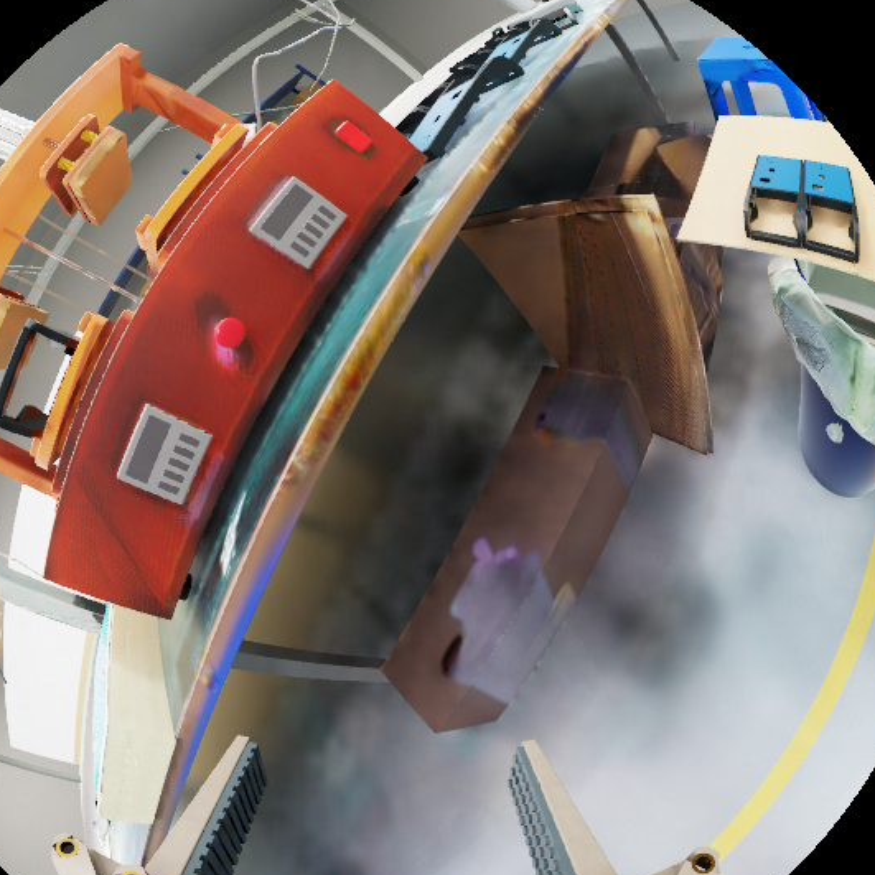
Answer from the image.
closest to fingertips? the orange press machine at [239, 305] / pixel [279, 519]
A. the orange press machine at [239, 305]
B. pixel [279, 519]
B. pixel [279, 519]
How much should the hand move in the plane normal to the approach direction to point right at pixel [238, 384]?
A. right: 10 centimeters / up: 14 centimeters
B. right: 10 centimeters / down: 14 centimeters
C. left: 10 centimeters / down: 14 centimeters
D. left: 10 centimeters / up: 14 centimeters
D. left: 10 centimeters / up: 14 centimeters
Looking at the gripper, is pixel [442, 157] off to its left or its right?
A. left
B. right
B. right
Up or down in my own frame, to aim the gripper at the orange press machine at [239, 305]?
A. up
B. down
A. up
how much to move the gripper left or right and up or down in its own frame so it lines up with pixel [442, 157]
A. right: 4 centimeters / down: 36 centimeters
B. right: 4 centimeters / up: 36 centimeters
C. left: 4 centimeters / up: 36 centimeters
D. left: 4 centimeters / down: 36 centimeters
B. right: 4 centimeters / up: 36 centimeters
